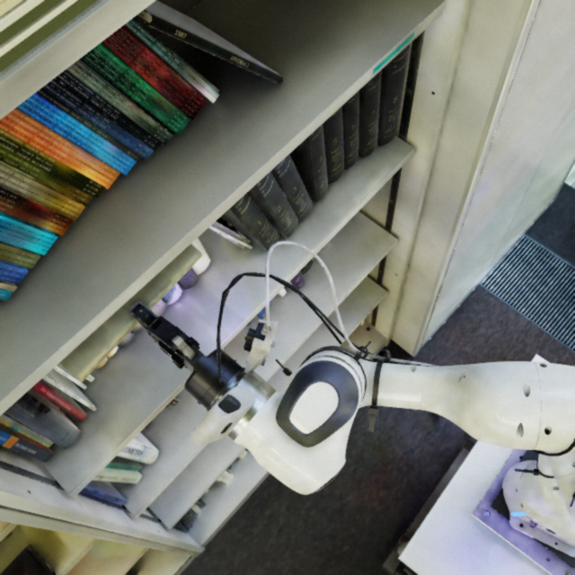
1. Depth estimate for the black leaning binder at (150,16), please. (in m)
Looks like 0.675 meters.
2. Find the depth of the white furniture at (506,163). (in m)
I'd say 1.499 meters.
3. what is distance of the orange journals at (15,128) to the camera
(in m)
Its depth is about 0.701 meters.
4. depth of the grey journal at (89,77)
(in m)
The depth is 0.727 meters.
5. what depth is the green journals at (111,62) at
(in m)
Its depth is about 0.738 meters.
